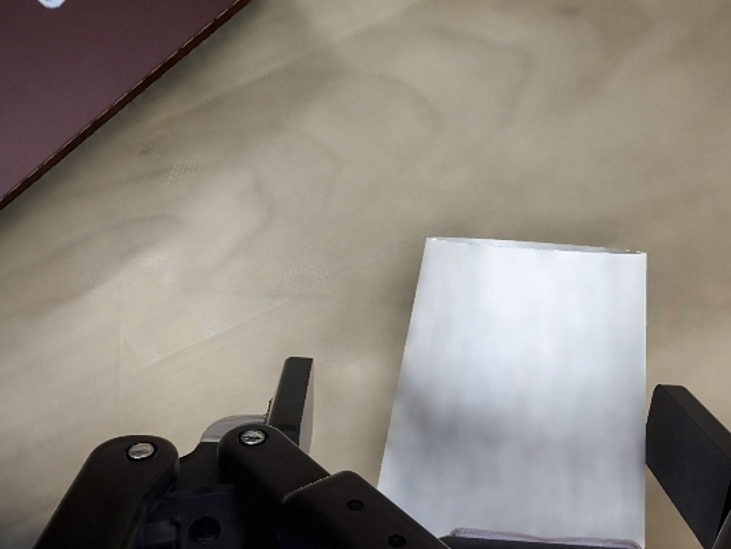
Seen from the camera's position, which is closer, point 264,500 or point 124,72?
point 264,500

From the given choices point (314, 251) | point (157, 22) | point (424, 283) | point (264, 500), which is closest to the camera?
point (264, 500)

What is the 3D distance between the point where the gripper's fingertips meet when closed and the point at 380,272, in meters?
0.04

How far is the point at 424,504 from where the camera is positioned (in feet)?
0.46

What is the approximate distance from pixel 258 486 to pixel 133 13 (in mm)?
92

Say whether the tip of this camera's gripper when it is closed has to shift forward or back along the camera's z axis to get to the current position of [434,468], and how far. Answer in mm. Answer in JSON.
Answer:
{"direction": "back", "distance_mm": 33}

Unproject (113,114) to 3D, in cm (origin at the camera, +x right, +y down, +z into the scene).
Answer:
(-6.4, -4.0, 15.9)

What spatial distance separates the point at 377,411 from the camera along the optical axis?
19.4 centimetres

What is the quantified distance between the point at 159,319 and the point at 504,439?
10.2 cm

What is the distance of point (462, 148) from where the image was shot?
0.17 meters

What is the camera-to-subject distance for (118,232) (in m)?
0.17

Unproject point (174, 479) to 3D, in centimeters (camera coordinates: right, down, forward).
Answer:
(-3.2, 3.5, 10.6)

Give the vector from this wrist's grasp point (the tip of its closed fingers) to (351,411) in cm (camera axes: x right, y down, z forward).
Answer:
(-3.4, 1.3, 2.3)

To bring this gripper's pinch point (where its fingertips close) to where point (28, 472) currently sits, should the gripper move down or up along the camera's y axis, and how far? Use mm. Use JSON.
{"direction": "down", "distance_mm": 29}

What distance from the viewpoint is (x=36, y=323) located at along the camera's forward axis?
0.573 feet

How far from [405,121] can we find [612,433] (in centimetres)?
9.5

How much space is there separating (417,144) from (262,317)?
0.218 ft

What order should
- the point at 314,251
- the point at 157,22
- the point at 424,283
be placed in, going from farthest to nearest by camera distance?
the point at 314,251 > the point at 424,283 > the point at 157,22

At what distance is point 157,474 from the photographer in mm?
102

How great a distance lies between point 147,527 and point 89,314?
0.286 feet

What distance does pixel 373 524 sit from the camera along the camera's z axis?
8.5cm

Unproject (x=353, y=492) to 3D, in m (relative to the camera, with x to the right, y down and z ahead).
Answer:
(-0.002, 0.032, 0.092)

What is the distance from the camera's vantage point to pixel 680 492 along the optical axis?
5.46 inches

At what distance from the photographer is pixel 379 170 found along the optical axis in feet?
0.57

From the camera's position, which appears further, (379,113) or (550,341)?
(379,113)
